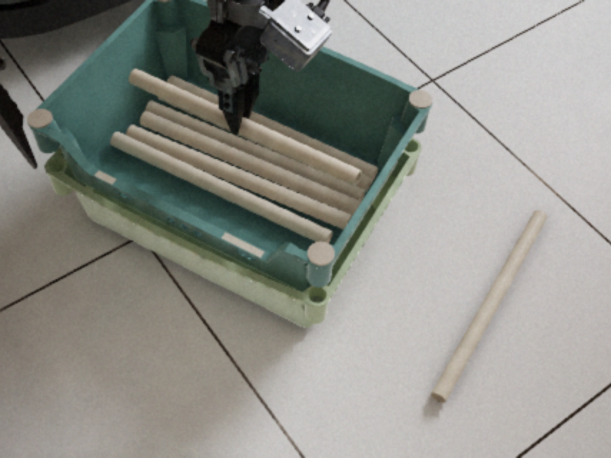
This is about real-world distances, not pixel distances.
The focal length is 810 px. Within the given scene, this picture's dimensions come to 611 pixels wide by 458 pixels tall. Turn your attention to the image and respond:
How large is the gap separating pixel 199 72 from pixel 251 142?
12.0cm

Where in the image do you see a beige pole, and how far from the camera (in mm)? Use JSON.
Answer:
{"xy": [342, 168], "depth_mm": 723}

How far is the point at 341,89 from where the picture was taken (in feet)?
2.643

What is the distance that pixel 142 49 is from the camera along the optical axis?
83.5 cm

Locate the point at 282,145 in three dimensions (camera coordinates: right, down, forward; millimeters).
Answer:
(-21, -77, 739)

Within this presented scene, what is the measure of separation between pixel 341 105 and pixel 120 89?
0.226m

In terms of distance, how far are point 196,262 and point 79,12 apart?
36.2cm

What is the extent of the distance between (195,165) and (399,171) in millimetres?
208

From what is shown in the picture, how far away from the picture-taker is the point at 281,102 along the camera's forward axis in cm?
85.6

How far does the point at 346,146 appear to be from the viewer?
845mm

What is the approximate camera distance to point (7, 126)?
0.544 metres

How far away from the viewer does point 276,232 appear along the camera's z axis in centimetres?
78.4

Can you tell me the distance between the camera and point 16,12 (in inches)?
35.62

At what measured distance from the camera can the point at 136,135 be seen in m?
0.825

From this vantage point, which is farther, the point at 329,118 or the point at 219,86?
the point at 329,118

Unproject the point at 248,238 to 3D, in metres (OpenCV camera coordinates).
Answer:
(-0.055, 0.009, 0.779)

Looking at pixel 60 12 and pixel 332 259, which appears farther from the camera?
pixel 60 12

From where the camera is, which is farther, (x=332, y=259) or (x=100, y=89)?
(x=100, y=89)
